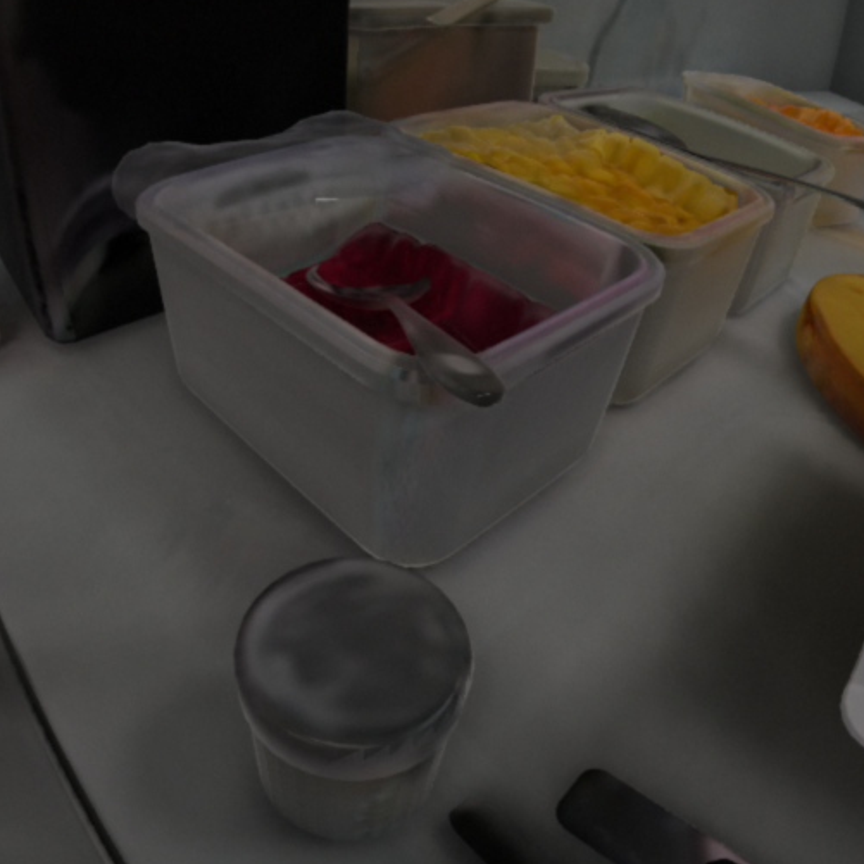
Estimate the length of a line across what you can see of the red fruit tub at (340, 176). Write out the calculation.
True size ≈ 22.6 cm
Edge pixels: (131, 218), (592, 440)
Size in the image = sqrt((592 - 131)^2 + (440 - 218)^2) = 512 px
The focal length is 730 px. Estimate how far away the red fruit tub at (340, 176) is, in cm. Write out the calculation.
Distance from the camera = focal length * true size / size in the image = 730 * 22.6 / 512 = 32.2 cm
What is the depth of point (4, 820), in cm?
20.3
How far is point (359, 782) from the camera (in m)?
0.167
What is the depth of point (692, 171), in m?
0.401
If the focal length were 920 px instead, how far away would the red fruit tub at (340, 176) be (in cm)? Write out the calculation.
Distance from the camera = focal length * true size / size in the image = 920 * 22.6 / 512 = 40.6 cm
